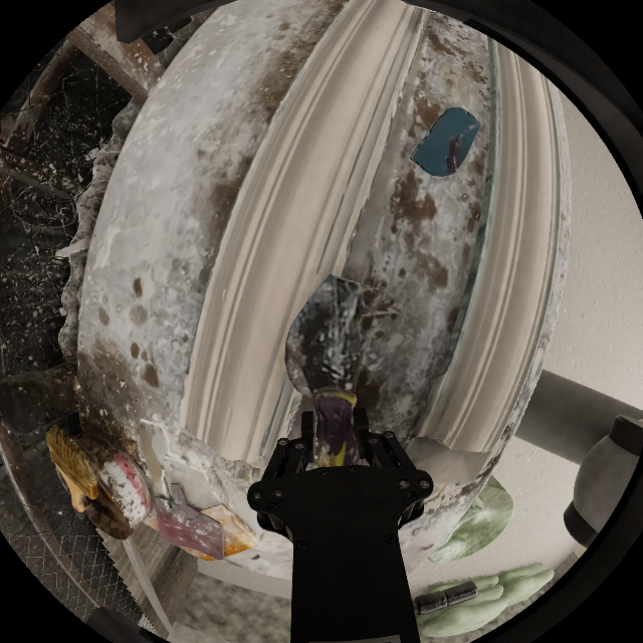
**In the gripper's own frame, what is the left/right and up/down move toward the spot at pixel (398, 363) in cm?**
Adjust 6.1 cm to the right and 1.0 cm up.

**In the gripper's own frame, what is the left/right and up/down move toward the mauve plastic scraper at (176, 526) in cm?**
Adjust 22.0 cm to the left and 24.7 cm down.

**In the gripper's own frame, what is the left/right and up/down move toward the purple handled scraper at (329, 315) in cm?**
Adjust 0.3 cm to the left and 6.7 cm up.

**In the gripper's own frame, what is the left/right and up/down move toward the blue scraper blade in cm?**
Adjust 12.4 cm to the right and 22.6 cm up.

**In the gripper's own frame, what is the left/right and up/down move toward the white molding at (498, 287) in cm?**
Adjust 15.0 cm to the right and 8.4 cm up.

**In the gripper's own frame, what is the left/right and up/down move toward the black grimy bottle in cm?**
Adjust 35.4 cm to the left and 3.2 cm down.

